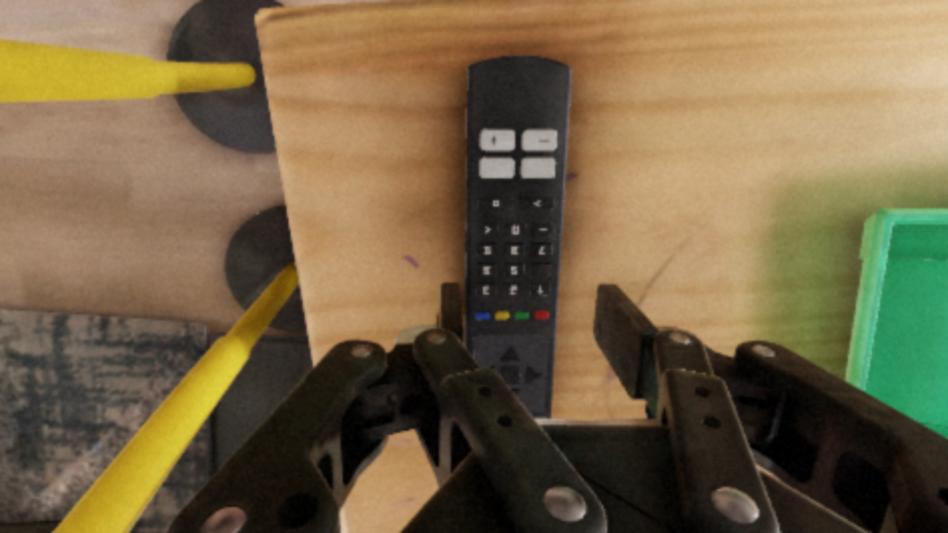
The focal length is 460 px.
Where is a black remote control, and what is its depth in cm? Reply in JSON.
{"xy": [512, 151], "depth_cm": 16.6}
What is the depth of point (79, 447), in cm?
130.3
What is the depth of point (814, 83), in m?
0.178
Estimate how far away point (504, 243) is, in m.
0.174
